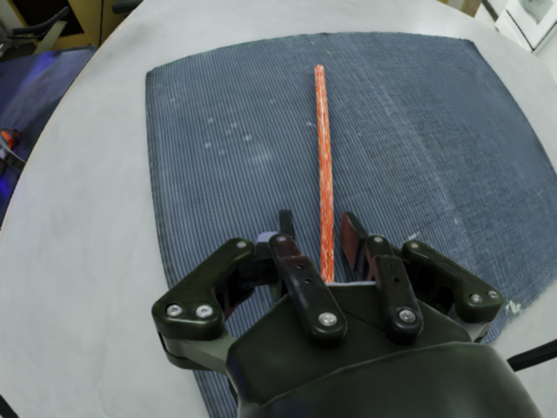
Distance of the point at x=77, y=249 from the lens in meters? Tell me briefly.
Around 0.170m.
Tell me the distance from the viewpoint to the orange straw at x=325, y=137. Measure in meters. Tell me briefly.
Looks like 0.193m.
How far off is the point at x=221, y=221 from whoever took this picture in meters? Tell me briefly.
Estimated at 0.179m.
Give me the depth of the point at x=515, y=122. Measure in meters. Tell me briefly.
0.230m or so.
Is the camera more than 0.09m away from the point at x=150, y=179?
yes
